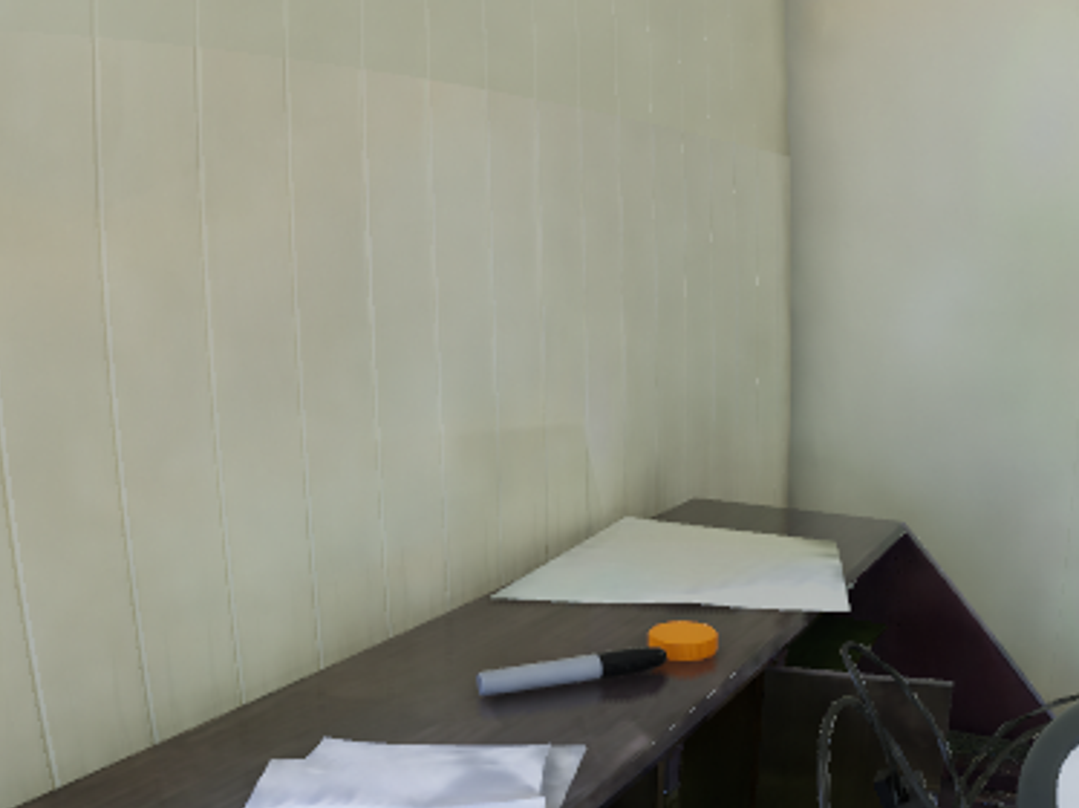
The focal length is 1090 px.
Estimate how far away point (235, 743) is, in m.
0.67
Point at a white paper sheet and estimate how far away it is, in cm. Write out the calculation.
Location: (702, 555)
Endpoints: (556, 558), (842, 568)
Size in pixels = sqrt((842 - 556)^2 + (568 - 558)^2) = 286 px
True size: about 27.7 cm
Depth = focal length * true size / size in pixels = 1090 * 27.7 / 286 = 105.6 cm
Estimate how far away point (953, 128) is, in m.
1.42
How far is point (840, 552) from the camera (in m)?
1.06
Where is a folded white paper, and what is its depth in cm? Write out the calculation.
Location: (483, 780)
Endpoints: (257, 785), (568, 792)
Size in pixels = sqrt((568 - 257)^2 + (792 - 785)^2) = 311 px
True size: about 17.7 cm
Depth = focal length * true size / size in pixels = 1090 * 17.7 / 311 = 62.0 cm
